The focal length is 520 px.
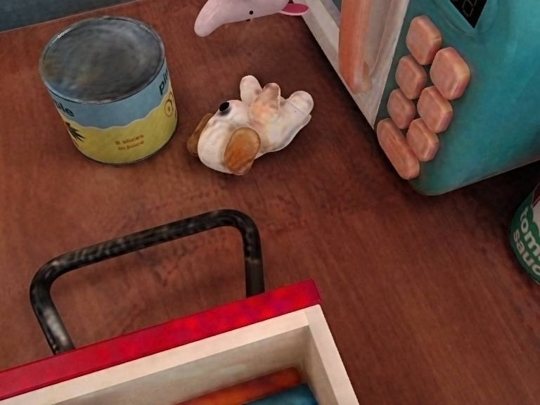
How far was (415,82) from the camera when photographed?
237 millimetres

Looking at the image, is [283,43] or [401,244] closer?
[401,244]

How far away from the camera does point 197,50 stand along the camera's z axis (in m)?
0.35

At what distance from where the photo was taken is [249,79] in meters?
0.30

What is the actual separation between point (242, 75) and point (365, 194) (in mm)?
116

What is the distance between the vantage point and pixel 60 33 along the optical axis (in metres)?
0.28

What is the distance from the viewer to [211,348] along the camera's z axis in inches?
6.39

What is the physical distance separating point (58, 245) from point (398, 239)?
0.18 meters

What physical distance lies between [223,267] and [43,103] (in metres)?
0.16

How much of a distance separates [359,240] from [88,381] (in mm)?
161

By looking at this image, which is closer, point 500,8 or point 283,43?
point 500,8

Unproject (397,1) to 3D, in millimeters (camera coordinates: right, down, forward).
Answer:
(58, -92, 239)

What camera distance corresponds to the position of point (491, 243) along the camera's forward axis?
277 mm

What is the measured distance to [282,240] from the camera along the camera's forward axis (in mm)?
277

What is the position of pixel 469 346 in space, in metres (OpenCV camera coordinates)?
(0.094, 0.068, 0.248)

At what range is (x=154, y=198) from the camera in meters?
0.29
